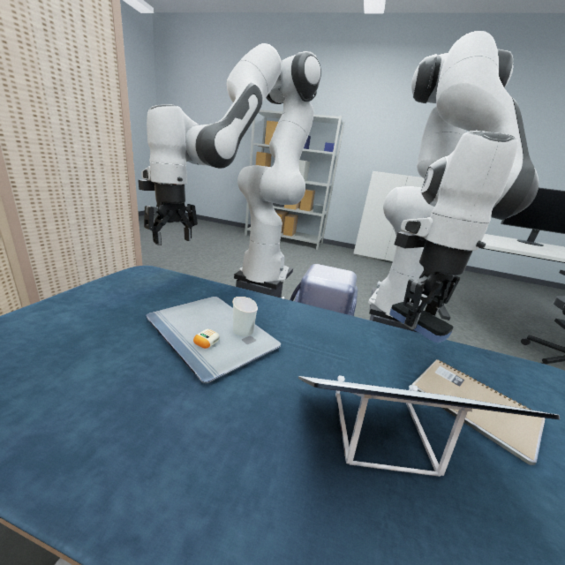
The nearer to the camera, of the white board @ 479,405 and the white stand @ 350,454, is the white board.
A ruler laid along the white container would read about four inches.
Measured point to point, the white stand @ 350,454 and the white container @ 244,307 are sixteen inches apart.
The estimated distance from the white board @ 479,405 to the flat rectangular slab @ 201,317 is twenty-four inches.
